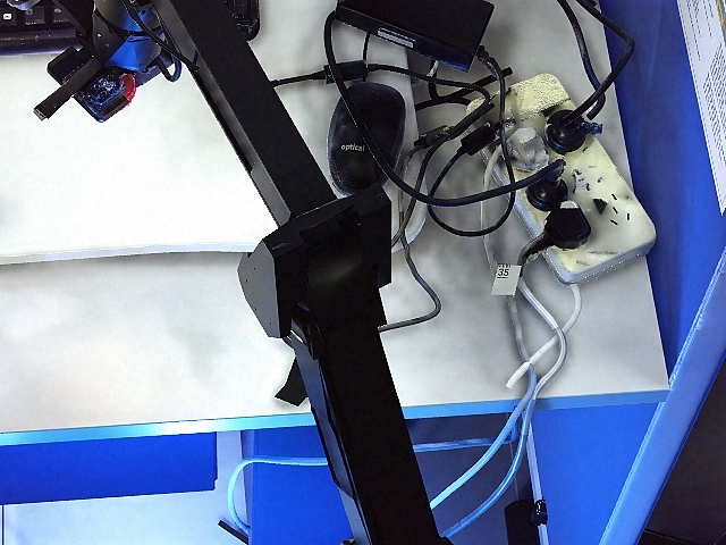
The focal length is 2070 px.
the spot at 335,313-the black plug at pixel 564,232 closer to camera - the spot at 335,313
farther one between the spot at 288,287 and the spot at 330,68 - the spot at 330,68
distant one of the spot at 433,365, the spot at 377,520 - the spot at 433,365
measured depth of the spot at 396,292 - 1.74 meters
